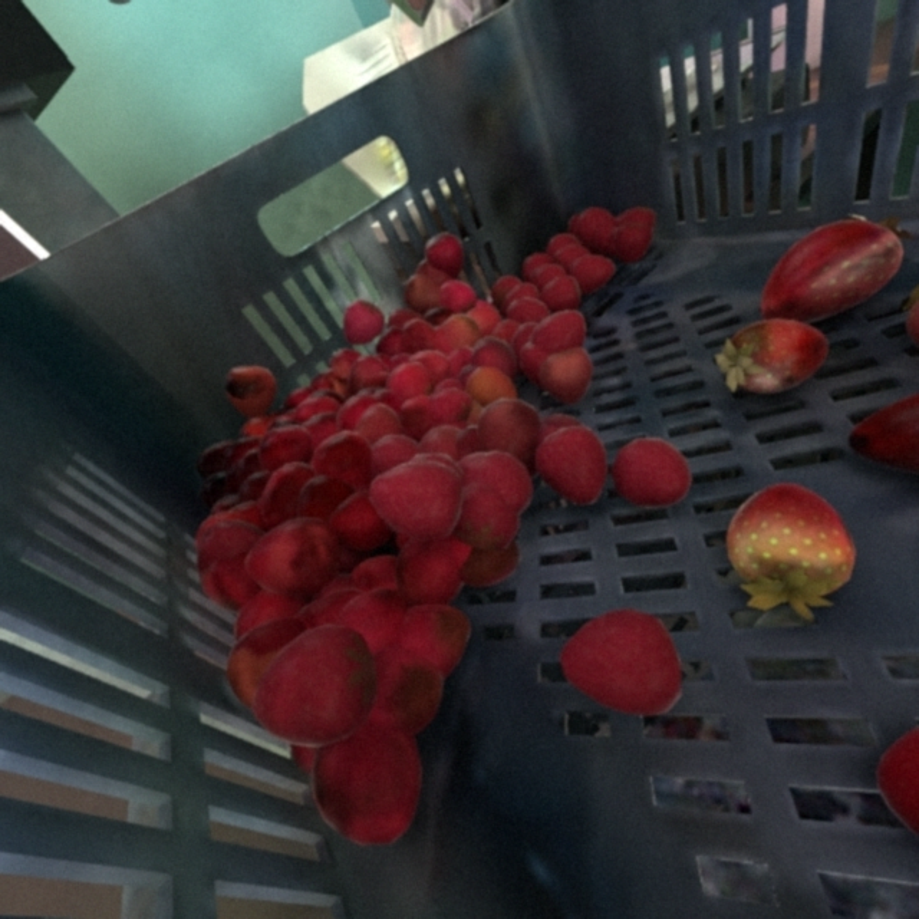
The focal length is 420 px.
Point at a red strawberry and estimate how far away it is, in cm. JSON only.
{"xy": [758, 346], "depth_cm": 16.3}
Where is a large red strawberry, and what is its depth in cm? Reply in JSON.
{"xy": [817, 267], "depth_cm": 17.5}
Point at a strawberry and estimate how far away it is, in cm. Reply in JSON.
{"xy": [768, 527], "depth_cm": 11.2}
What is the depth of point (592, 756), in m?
0.115
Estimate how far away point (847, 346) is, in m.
0.278
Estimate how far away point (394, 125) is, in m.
0.266
